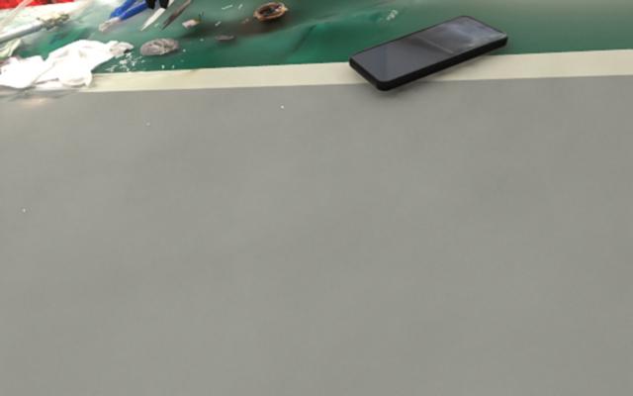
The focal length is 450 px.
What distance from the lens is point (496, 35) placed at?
495 mm

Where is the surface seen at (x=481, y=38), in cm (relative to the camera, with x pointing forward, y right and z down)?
(49.5, 18.3, -17.7)

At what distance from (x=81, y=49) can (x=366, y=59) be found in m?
0.462

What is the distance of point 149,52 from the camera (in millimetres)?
647

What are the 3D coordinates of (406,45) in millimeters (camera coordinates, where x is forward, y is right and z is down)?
(509, 102, -174)

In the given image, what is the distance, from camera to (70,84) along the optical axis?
61.9cm

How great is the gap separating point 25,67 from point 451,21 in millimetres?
617

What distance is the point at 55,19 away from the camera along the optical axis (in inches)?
31.70

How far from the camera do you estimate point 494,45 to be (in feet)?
1.588

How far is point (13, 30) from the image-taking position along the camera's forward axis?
76.1 cm

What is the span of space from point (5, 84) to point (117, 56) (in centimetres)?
16.2

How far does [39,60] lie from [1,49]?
4.07 inches

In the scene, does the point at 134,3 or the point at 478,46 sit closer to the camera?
the point at 478,46

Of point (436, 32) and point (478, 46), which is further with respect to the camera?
point (436, 32)

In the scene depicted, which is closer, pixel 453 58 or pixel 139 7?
pixel 453 58

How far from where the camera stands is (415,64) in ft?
1.555

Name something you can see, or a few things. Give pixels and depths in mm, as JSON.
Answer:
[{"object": "blue side cutters", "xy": [122, 12], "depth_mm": 794}, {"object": "white cloth", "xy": [62, 66], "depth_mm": 647}, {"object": "round watch case", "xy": [264, 10], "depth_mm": 687}, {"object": "jointed light grey tube", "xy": [54, 18], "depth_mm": 804}, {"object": "black smartphone", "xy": [390, 69], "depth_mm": 475}]

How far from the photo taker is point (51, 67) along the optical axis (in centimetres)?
67.7
